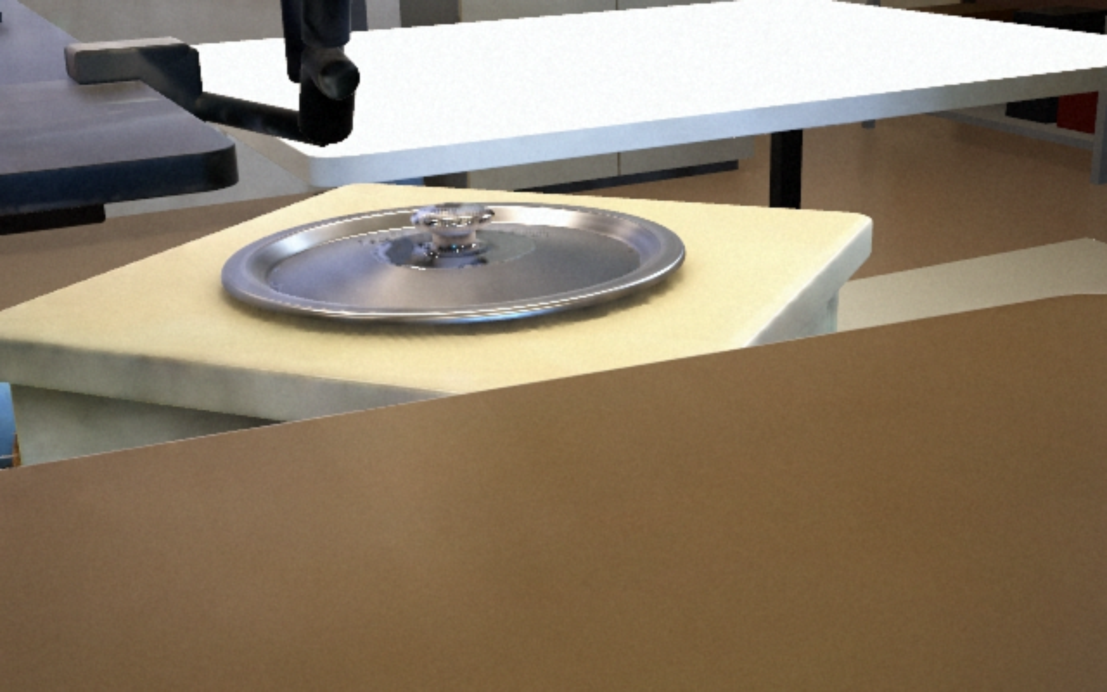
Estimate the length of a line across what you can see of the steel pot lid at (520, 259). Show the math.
Real span ≈ 9.6 cm
Opposite edges: (221, 274), (686, 251)
Apparent span = √((686 - 221)² + (274 - 251)²) = 466 px
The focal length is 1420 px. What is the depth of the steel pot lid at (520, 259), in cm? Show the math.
Distance from the camera = focal length · real span / apparent span = 1420 · 9.6 / 466 = 29.3 cm
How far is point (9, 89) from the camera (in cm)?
84.9
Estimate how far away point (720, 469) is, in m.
0.16
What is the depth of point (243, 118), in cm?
86.2
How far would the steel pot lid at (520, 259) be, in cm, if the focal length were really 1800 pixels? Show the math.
Distance from the camera = focal length · real span / apparent span = 1800 · 9.6 / 466 = 37.1 cm
